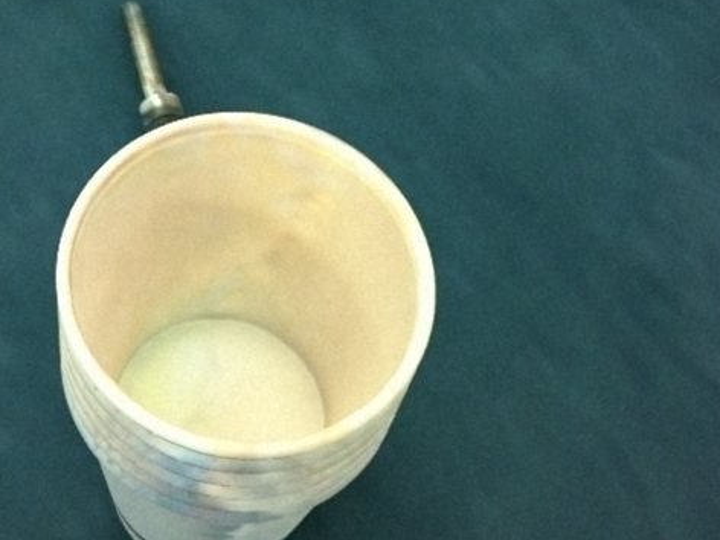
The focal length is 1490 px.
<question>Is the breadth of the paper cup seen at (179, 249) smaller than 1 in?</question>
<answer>No</answer>
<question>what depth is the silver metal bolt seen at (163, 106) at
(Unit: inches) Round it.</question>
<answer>About 18 in</answer>
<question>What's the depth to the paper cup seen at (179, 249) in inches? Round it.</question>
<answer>About 14 in</answer>
